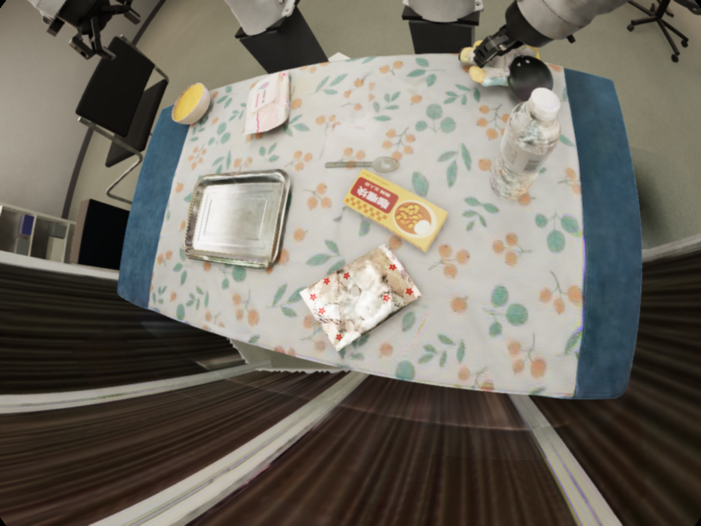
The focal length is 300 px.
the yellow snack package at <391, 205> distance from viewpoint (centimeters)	43.6
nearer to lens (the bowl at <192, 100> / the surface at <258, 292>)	surface at <258, 292>
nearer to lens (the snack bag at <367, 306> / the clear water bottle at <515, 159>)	clear water bottle
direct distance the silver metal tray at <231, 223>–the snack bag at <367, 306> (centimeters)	31.9
